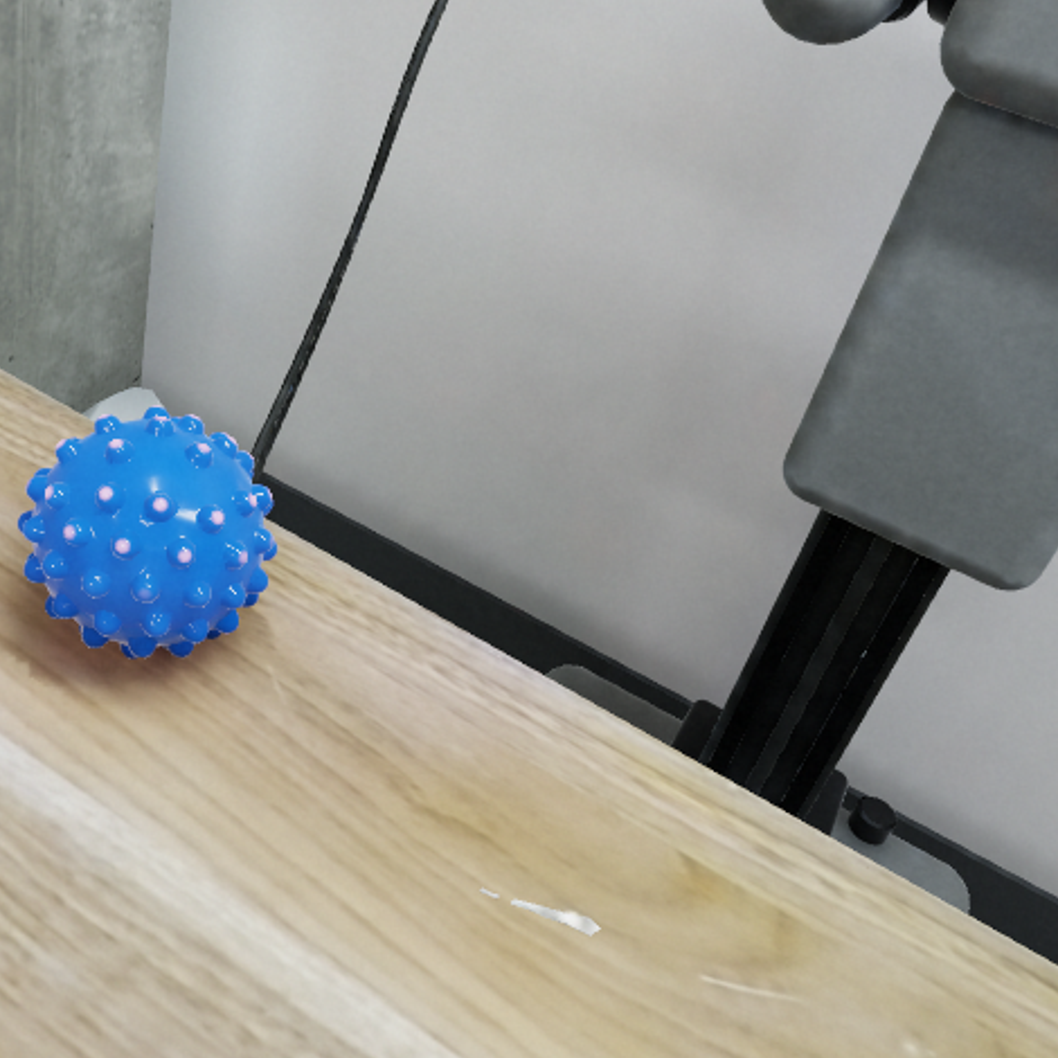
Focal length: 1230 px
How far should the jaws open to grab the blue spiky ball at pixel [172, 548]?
~2.1 inches

